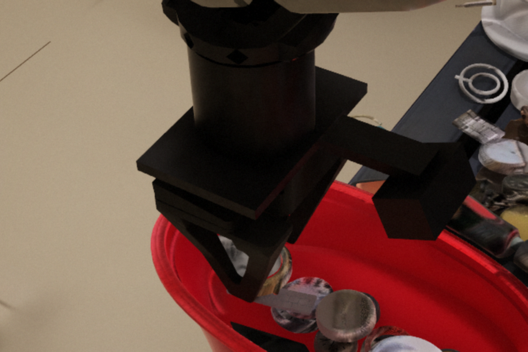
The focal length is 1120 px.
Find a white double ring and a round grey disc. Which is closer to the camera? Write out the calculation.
White double ring: pixel (478, 99), depth ≈ 78.7 cm
Round grey disc: pixel (341, 310), depth ≈ 59.8 cm
Comparison: 59.8 < 78.7
Closer to the camera: round grey disc
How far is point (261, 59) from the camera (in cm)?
46.8
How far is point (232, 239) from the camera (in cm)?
51.8
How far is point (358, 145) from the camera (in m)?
0.491
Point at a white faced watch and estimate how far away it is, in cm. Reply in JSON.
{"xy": [513, 156], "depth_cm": 71.7}
